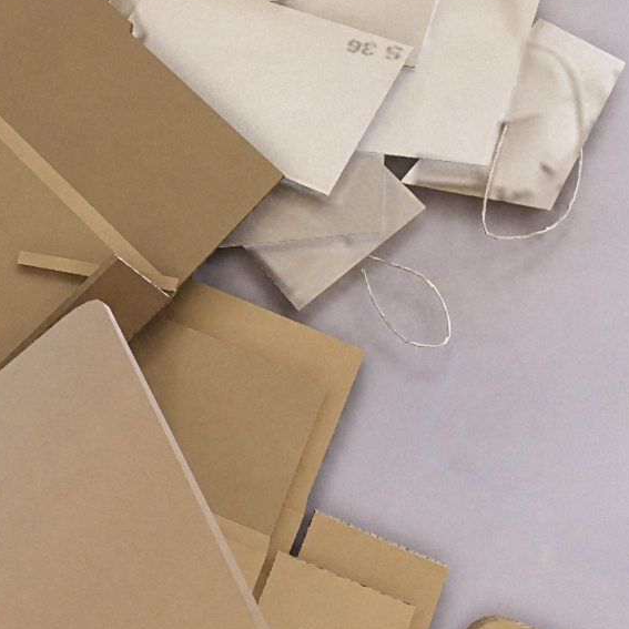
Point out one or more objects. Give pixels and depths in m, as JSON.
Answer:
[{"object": "brown cardboard strip", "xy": [32, 257], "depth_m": 0.186}, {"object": "brown cardboard blank", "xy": [221, 325], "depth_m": 0.193}]

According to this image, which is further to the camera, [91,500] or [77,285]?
[77,285]

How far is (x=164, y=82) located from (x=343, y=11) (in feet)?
0.232

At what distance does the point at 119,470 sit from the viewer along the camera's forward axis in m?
0.071

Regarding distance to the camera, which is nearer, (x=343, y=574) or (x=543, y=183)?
(x=343, y=574)

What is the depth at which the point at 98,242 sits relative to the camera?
0.189 metres

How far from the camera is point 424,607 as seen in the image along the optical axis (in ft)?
0.591

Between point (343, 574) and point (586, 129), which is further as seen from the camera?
point (586, 129)

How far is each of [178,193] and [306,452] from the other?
92 mm

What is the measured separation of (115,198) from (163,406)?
0.225 feet

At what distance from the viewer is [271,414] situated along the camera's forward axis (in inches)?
7.36

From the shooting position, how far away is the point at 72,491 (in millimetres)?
74

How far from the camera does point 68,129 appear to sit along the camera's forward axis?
193 millimetres

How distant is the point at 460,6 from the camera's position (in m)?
0.212

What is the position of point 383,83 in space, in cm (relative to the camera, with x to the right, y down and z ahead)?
(2.4, -8.0, 20.2)

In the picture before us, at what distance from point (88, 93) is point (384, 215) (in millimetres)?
106

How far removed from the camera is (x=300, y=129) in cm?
19.9

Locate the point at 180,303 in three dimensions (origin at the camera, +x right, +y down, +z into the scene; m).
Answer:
(-0.044, -0.004, 0.194)
